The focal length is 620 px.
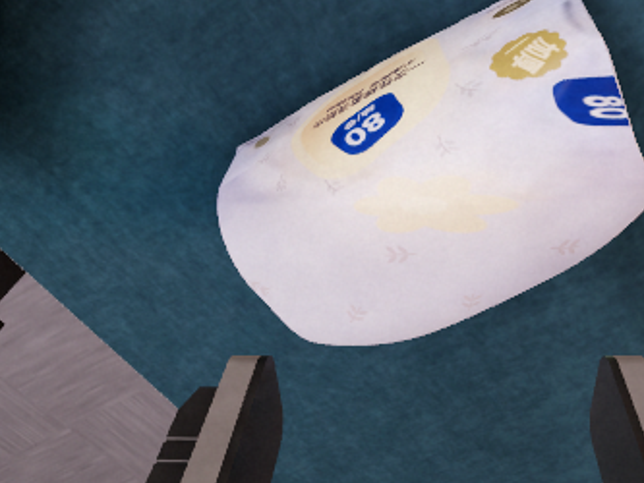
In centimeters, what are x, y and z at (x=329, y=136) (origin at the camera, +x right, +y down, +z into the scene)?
(0.4, -4.9, 28.4)

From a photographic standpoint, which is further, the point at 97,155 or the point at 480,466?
the point at 480,466

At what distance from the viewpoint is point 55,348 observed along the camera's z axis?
1609 millimetres

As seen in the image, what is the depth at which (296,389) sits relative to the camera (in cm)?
48.3

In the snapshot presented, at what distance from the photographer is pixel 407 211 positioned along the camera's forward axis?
0.856 feet

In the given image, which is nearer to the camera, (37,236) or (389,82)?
(389,82)

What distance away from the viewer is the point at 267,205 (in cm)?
29.6

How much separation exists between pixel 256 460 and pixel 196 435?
0.011 metres

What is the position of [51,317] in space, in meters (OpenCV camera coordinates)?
(-0.595, 0.165, 1.554)

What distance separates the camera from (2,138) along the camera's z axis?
0.392 meters

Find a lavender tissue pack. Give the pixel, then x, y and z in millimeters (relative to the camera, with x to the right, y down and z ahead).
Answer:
(372, 223), at (23, -8, 268)

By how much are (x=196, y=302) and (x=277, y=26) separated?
202 millimetres

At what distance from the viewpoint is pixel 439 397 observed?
470 millimetres

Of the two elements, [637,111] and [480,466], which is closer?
[637,111]

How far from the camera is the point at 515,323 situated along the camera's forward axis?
0.422m

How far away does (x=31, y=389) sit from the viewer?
66.88 inches

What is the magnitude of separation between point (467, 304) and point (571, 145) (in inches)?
3.50

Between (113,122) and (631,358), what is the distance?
0.334 m
